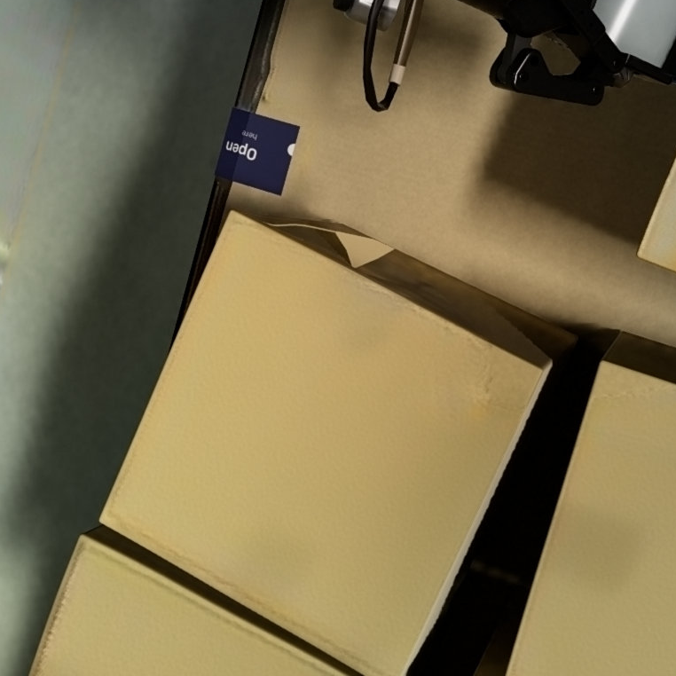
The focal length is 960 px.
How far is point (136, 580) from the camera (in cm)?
71.5
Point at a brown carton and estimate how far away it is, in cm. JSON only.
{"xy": [342, 479], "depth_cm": 68.8}
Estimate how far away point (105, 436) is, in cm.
204.1
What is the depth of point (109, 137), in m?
2.043
